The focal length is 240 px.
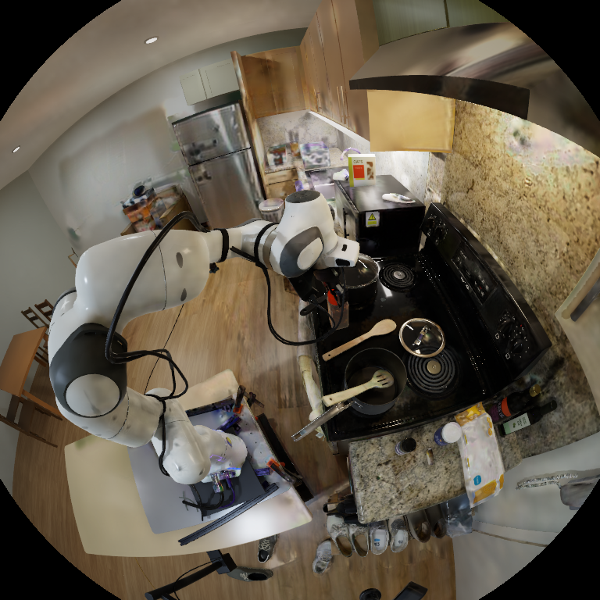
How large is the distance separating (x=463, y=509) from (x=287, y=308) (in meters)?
1.965

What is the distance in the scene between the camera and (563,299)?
1.144 ft

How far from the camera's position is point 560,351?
0.360 meters

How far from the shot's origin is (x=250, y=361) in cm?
186.5

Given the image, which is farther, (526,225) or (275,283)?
(275,283)

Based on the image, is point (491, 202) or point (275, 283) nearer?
point (491, 202)

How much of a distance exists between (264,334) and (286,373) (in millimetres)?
415

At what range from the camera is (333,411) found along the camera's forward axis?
576mm

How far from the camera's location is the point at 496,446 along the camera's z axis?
0.478 m

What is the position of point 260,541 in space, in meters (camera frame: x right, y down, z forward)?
(-0.237, 1.449, 0.911)

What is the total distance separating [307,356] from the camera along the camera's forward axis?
89.4 centimetres

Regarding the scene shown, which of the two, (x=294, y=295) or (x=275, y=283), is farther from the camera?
(x=275, y=283)

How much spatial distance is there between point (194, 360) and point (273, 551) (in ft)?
5.394

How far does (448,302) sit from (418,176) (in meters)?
0.677

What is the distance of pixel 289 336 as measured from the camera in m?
1.969

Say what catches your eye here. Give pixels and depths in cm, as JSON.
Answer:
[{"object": "grey pot", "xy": [383, 398], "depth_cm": 66.7}, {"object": "trainer", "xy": [381, 539], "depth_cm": 62.7}, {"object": "wooden cooking utensil", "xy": [380, 329], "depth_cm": 83.5}]

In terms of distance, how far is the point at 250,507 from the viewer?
558 mm

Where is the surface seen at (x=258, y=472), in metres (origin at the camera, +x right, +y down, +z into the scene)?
(-0.138, 0.570, 0.647)
